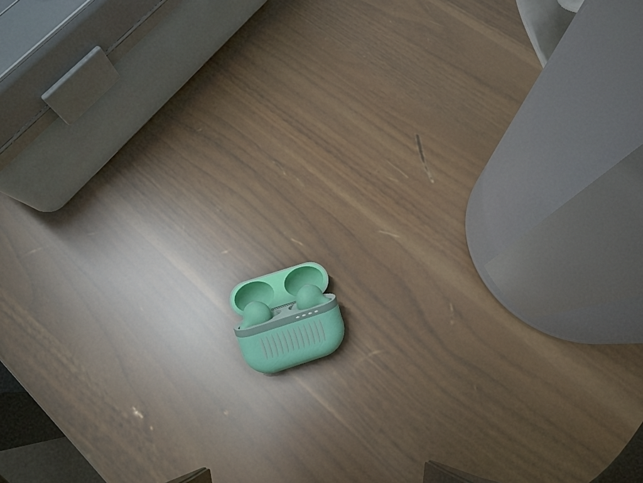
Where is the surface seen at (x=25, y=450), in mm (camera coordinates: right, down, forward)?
(-721, 508, 1028)

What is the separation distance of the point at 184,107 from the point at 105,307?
0.489 feet

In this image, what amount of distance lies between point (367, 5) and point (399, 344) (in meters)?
0.261

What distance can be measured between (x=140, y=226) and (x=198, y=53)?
0.131 m

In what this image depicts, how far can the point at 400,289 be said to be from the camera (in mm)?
263

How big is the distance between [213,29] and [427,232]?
8.15 inches

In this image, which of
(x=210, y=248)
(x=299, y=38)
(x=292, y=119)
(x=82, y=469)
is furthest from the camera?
(x=82, y=469)

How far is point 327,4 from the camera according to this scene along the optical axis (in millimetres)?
334

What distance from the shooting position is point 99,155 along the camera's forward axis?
27.9 cm

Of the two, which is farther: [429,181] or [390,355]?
[429,181]

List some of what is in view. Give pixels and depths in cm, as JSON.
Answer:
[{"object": "mint earbud case", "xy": [271, 343], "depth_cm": 22.9}]

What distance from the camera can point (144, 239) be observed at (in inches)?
10.80

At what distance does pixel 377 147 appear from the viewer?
0.294 m

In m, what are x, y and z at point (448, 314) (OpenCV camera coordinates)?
(0.077, 0.045, 0.258)

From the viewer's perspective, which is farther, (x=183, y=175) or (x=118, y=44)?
(x=183, y=175)

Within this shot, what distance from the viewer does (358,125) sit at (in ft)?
0.984

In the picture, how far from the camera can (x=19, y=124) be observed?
0.211m

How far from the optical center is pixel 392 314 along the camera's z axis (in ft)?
0.848
